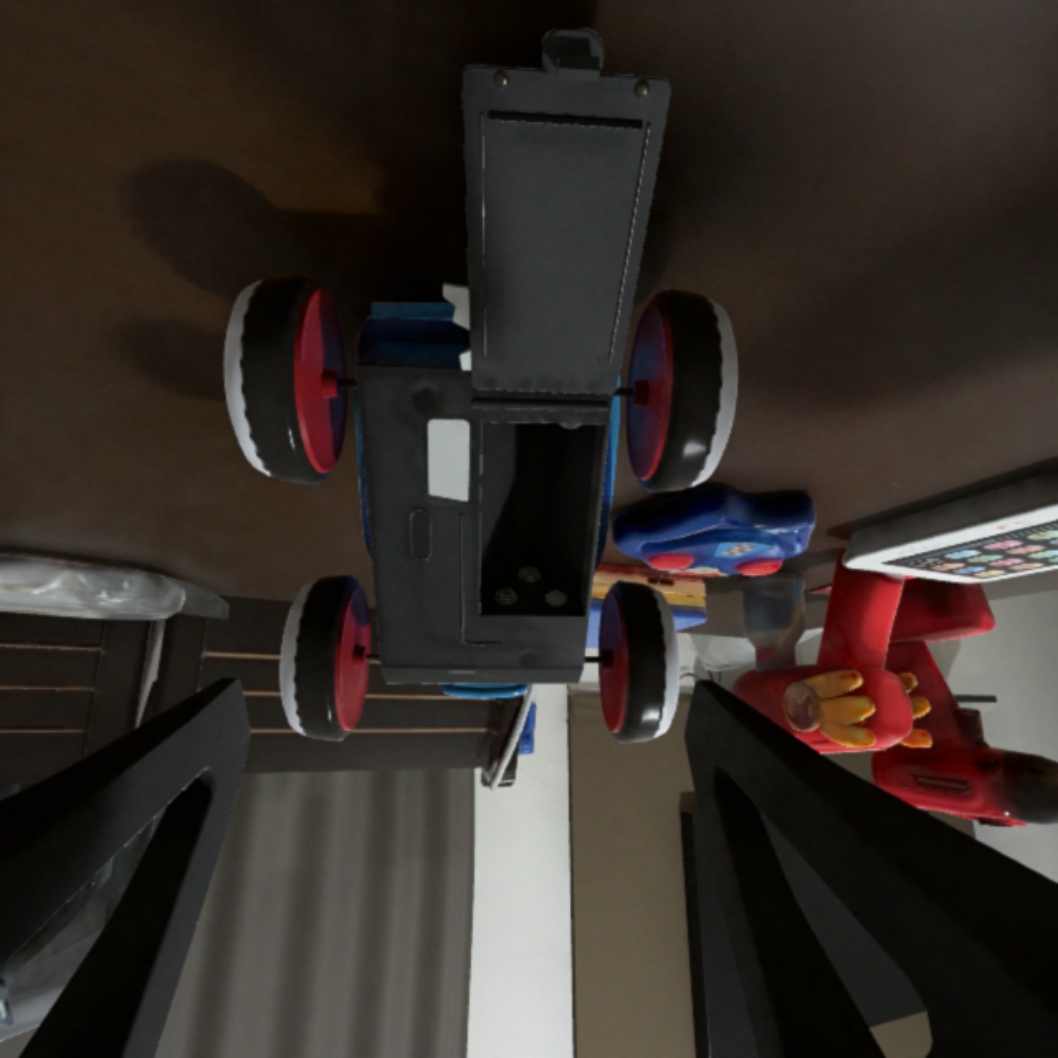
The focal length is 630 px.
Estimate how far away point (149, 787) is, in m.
0.08
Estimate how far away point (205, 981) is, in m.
1.09
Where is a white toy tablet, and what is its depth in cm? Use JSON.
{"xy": [994, 523], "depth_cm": 30.9}
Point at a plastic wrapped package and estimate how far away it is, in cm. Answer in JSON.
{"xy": [60, 590], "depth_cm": 43.5}
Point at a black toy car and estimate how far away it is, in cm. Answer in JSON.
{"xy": [554, 190], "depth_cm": 11.1}
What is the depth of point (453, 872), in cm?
128.6
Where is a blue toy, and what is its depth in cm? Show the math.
Location: (698, 544)
Edges: (611, 531), (811, 531)
Size in the image = 811 − 611 = 200 px
True size ≈ 10.3 cm
Distance = focal length × true size ÷ size in the image = 630 × 10.3 ÷ 200 = 32.4 cm
